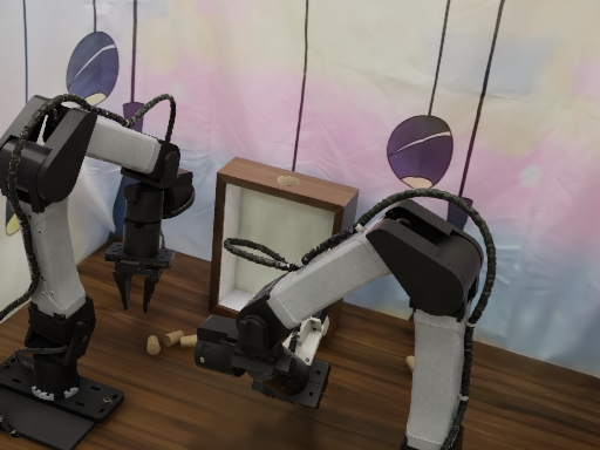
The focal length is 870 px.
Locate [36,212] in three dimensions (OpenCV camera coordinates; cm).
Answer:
(-33.4, -1.6, 110.8)

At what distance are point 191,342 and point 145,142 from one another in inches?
14.11

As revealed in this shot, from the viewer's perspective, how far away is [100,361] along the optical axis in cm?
138.5

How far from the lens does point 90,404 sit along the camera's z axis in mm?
1268

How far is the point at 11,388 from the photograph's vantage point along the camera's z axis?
1286mm

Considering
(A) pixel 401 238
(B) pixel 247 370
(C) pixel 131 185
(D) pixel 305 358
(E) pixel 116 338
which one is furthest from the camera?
(E) pixel 116 338

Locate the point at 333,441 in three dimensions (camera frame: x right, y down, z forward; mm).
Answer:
(49, 317, 1277)

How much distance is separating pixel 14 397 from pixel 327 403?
467 millimetres

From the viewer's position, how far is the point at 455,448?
3.480 feet

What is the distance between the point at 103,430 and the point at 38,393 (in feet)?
0.368

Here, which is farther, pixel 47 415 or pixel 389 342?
pixel 389 342

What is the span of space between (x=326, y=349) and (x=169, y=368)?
26.7 cm

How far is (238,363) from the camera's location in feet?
3.699

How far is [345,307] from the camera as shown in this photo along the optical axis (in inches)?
62.61

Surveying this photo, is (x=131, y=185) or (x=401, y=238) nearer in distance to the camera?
(x=401, y=238)

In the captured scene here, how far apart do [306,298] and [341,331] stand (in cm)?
49.3

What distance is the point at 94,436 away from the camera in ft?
4.058

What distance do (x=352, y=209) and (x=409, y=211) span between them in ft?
1.334

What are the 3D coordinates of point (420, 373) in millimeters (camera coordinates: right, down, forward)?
(140, 173, 1018)

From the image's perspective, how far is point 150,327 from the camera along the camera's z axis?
1478mm

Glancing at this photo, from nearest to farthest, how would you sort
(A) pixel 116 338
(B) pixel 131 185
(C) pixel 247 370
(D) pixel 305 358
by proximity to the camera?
(C) pixel 247 370
(D) pixel 305 358
(B) pixel 131 185
(A) pixel 116 338

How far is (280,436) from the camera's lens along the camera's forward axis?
1275 mm
